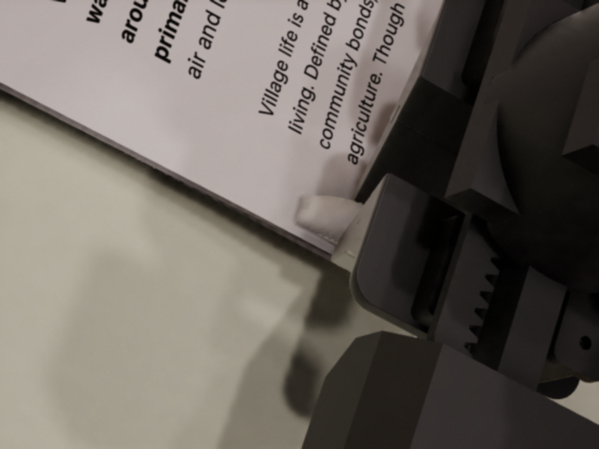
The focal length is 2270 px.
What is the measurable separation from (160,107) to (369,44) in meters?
0.06

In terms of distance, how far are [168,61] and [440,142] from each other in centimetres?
7.5

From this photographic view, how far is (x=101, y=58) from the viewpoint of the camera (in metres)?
0.54

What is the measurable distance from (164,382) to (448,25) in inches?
4.41

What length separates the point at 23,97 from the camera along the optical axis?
0.53 metres

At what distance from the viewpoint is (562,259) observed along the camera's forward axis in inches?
17.99

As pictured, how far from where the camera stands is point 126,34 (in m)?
0.54

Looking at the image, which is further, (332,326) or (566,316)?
(332,326)

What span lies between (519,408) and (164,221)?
0.423 feet

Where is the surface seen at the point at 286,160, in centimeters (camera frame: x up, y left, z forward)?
(1.6, 0.3, 55.4)

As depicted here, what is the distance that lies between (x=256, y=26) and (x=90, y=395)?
0.10 meters

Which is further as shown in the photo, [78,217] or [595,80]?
[78,217]

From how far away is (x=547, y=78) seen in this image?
443mm

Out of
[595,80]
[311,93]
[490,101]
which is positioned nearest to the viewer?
[595,80]

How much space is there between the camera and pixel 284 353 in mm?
557

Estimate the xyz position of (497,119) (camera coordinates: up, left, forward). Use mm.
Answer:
(21, -40, 456)

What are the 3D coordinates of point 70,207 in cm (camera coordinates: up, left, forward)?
(0.4, 5.4, 53.6)

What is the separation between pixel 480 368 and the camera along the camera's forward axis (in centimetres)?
44.8

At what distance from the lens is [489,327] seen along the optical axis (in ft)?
1.54

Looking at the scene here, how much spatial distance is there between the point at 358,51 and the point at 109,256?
8.7cm

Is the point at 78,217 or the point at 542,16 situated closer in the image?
the point at 542,16

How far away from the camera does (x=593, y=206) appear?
43.6 cm

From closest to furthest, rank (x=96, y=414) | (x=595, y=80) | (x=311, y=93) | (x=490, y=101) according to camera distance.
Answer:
(x=595, y=80)
(x=490, y=101)
(x=96, y=414)
(x=311, y=93)
